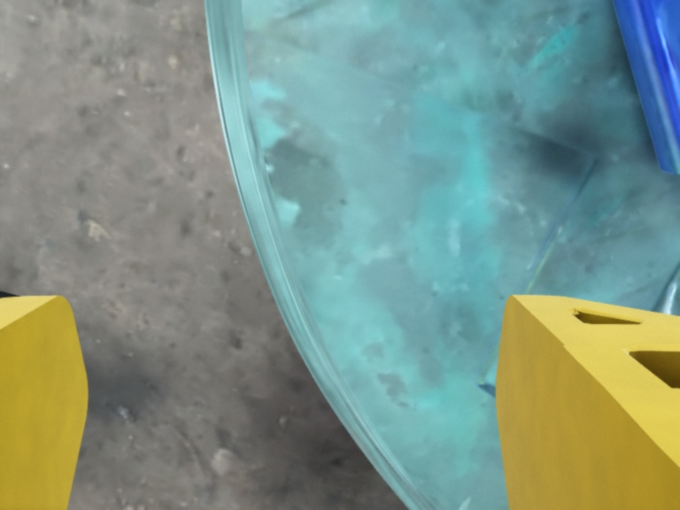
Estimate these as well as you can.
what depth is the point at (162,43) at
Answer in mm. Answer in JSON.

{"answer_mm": 592}

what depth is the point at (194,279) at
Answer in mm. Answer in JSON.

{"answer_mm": 638}

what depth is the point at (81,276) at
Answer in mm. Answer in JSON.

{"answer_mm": 632}

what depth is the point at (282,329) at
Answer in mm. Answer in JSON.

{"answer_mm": 651}

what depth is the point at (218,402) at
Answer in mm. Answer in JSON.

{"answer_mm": 664}

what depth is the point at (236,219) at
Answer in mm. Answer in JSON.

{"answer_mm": 627}

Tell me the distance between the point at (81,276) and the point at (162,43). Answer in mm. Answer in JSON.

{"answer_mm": 202}

